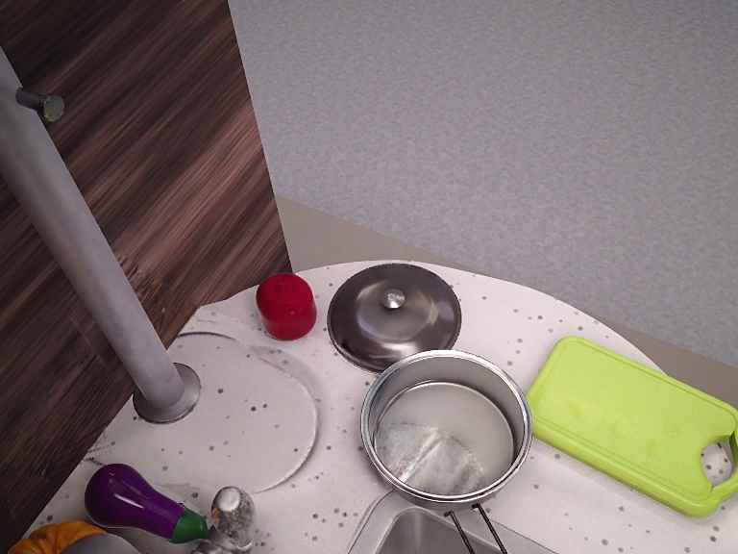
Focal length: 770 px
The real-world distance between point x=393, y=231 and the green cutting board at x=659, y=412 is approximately 86.2 centimeters.
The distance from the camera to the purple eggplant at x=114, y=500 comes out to 43.8 centimeters.
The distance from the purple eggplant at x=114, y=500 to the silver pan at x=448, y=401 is 20.8 centimeters.
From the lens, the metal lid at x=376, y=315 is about 52.4 centimeters away.
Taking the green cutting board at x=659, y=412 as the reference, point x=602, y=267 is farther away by 76.2 centimeters.
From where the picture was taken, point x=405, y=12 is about 167.6 centimeters away.
